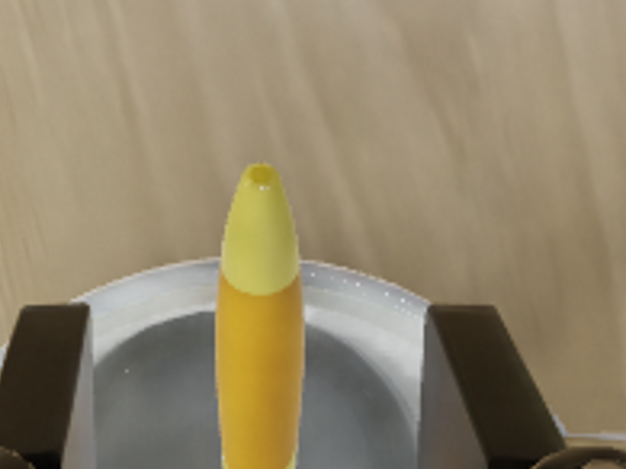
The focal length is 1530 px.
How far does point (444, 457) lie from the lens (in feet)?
0.479

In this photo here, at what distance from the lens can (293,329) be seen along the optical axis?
179mm

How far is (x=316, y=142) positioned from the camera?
0.276 metres

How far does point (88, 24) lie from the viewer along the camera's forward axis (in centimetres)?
27.1

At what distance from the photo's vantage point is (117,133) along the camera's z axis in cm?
27.3

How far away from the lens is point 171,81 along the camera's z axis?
0.273 m

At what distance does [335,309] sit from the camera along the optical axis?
0.635ft

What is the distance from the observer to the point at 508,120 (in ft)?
0.912

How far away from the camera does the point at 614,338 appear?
0.282 meters
